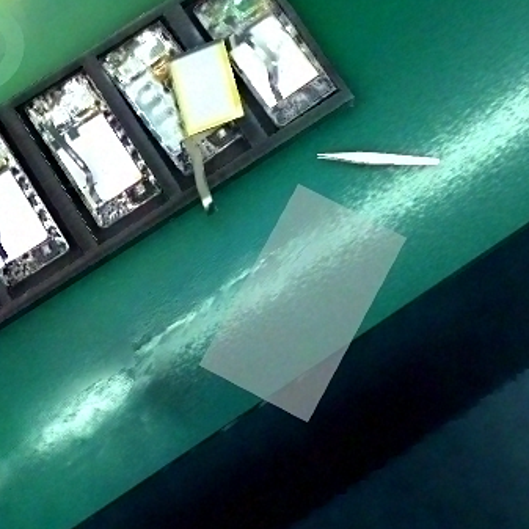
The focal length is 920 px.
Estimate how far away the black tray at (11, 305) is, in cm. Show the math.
Real size ≈ 20.2 cm
Opposite edges: (39, 78), (142, 240)
Size in the image = √((142 - 39)² + (240 - 78)²) = 192 px
Depth = focal length × real size / size in the image = 920 × 20.2 / 192 = 96.8 cm
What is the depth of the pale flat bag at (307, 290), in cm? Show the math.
Real size ≈ 20.6 cm
Opposite edges: (253, 393), (351, 210)
Size in the image = √((351 - 253)² + (393 - 210)²) = 208 px
Depth = focal length × real size / size in the image = 920 × 20.6 / 208 = 91.1 cm
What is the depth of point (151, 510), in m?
1.632
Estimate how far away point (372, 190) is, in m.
0.915
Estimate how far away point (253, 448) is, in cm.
162.8
